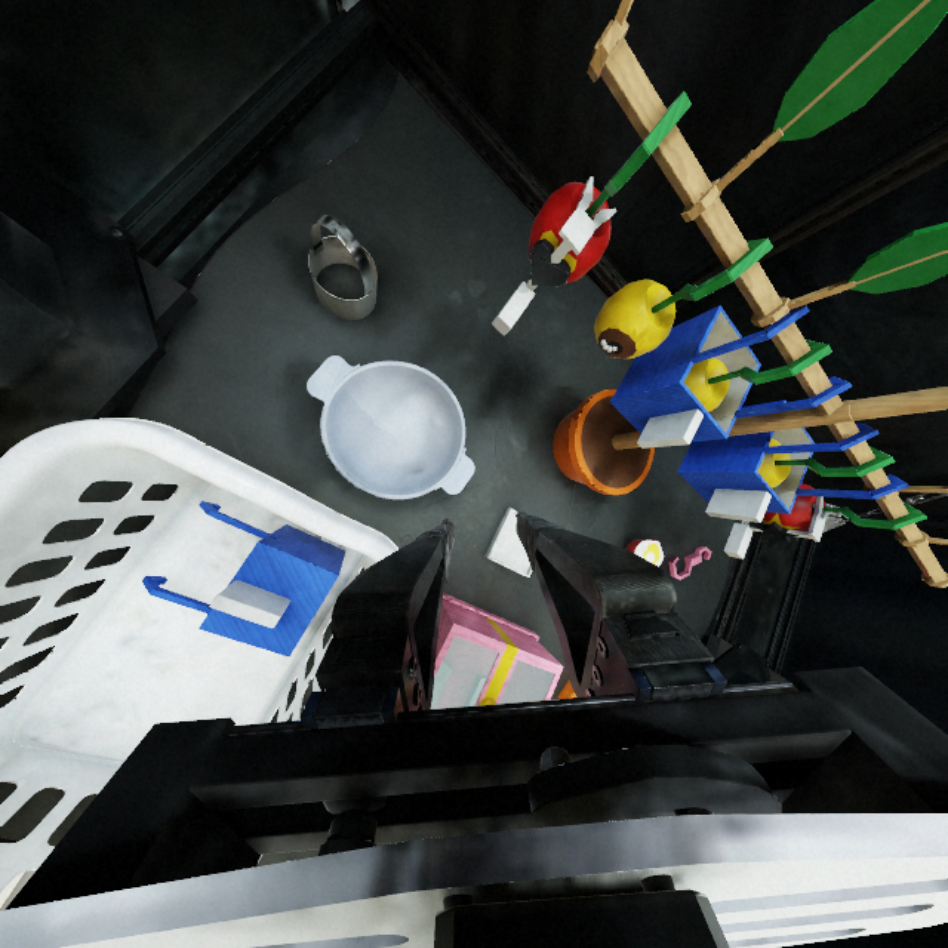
Which way, and how far, should the hand shift sideways to be centered on the metal cutter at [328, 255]? Roughly is fine. Say it as you would aloud.
Answer:
Left thirteen centimetres.
In this picture, how far from the camera is the metal cutter? Roughly is fine. Say it as you would aloud.
Answer:
Twenty-six centimetres.
I'm the arm. In my wrist camera, how far is the blue box at [661, 411] above or below where I'm pointing? Roughly is fine. Say it as you would aloud.
Answer:
Up four centimetres.
Looking through the wrist camera, do I go up or down to face the yellow apple at [648, 323] head-on?
Answer:
Up.
Along the approach direction, how far is the blue box at [661, 411] past the fingertips? Roughly is fine. Say it as you would aloud.
Answer:
Eight centimetres.
The spot at pixel [390, 289] vs the spot at pixel [633, 40], closer to tool tip?
Answer:
The spot at pixel [390, 289].
From the camera, how far is the spot at pixel [177, 618]? Roughly is fine. Say it as you would aloud.
Answer:
Twenty-three centimetres.
